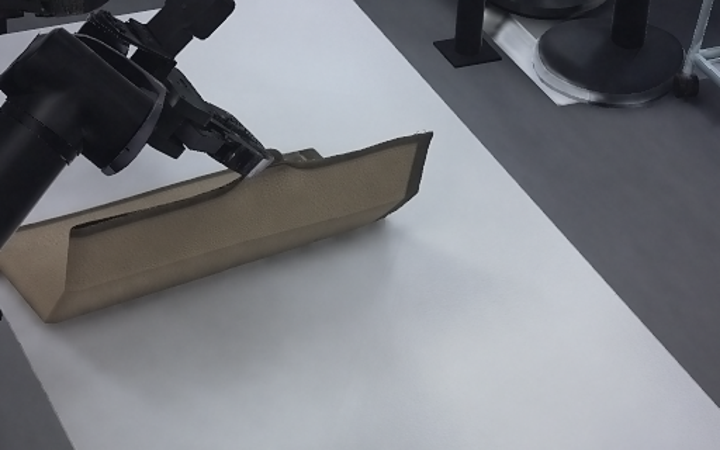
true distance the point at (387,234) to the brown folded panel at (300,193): 0.18 m
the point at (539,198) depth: 4.04 m
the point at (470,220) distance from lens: 2.50 m
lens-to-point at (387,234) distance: 2.47 m
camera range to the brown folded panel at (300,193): 2.31 m
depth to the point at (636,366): 2.29 m
